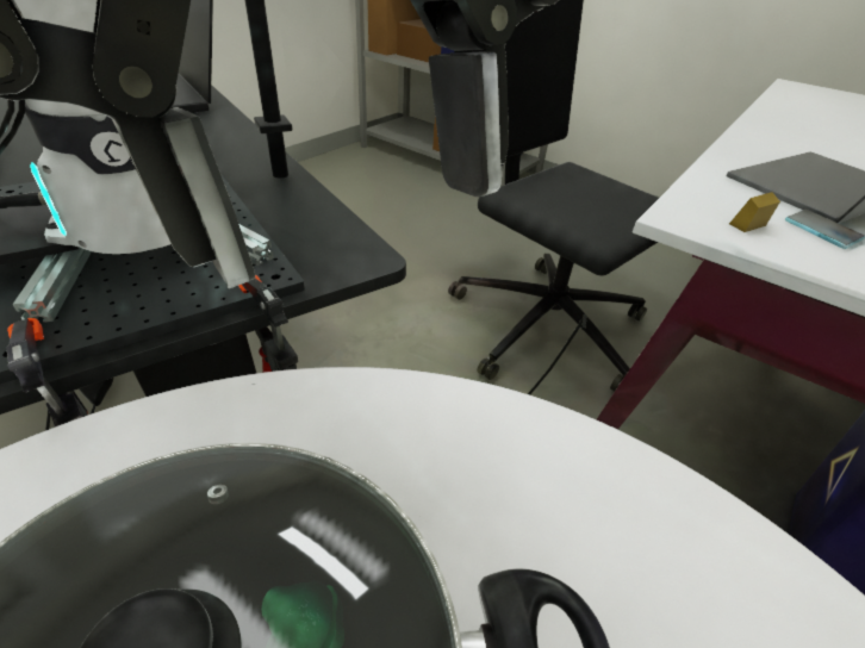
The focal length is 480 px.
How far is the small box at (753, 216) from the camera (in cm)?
79.0
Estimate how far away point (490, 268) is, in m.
2.040
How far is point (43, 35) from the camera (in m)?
0.080
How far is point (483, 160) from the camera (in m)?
0.135
